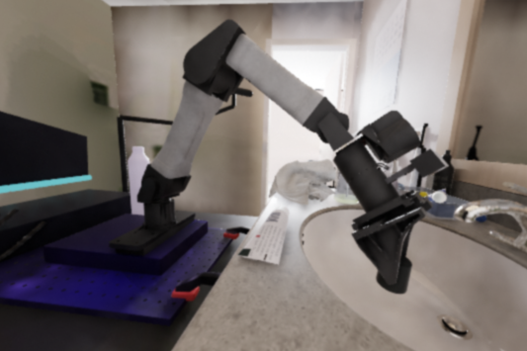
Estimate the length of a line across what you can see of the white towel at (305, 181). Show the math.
Actual size ≈ 19.9 cm
Edge pixels: (272, 183), (330, 181)
Size in pixels = √((330 - 272)² + (183 - 181)²) = 58 px
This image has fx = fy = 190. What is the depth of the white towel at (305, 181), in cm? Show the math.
Distance = focal length × actual size / size in pixels = 190 × 19.9 / 58 = 65.2 cm
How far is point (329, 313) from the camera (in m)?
0.189
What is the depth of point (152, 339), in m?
0.273
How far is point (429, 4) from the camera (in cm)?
81.9
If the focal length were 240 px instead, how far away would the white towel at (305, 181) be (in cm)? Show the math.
Distance = focal length × actual size / size in pixels = 240 × 19.9 / 58 = 82.3 cm
